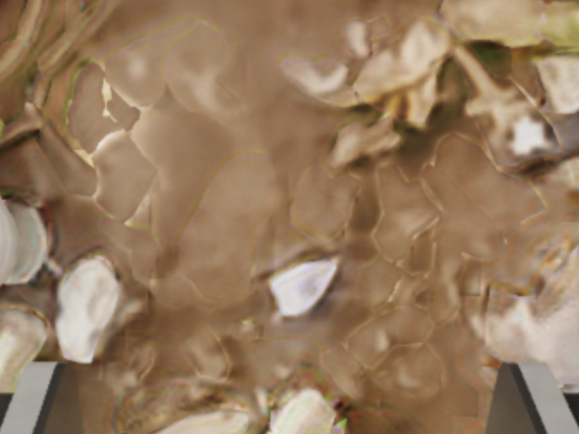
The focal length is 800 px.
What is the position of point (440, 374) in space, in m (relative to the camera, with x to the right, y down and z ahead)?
(0.050, 0.053, 0.264)

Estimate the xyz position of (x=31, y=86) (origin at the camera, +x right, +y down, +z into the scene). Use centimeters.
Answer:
(-9.0, -4.5, 28.3)

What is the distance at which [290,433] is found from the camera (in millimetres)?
252

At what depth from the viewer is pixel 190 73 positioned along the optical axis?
0.897 feet

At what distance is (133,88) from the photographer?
277 millimetres

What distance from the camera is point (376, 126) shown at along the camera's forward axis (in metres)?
0.271

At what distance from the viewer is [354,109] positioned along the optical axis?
0.903ft

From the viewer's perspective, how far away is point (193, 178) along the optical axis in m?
0.277

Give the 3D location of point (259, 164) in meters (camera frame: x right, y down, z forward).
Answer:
(-0.010, -0.017, 0.272)

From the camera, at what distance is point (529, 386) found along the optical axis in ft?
0.415

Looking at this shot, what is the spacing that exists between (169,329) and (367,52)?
11.5 centimetres

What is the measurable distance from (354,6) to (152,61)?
2.76 inches

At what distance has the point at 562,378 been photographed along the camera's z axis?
0.244m

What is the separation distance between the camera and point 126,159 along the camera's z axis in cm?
27.6
